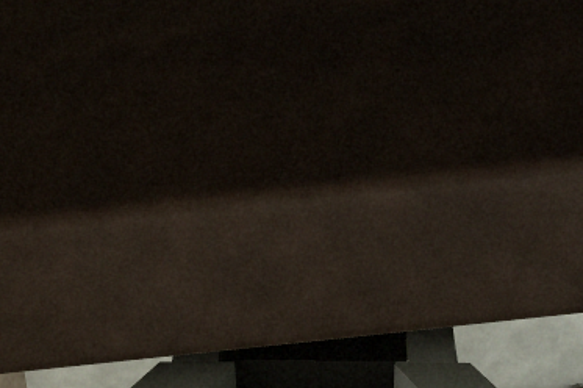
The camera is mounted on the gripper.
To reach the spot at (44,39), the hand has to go left.
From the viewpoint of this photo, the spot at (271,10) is 6 inches away.
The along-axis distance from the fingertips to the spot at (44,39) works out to 1 inch.
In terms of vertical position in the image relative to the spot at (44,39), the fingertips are further down.
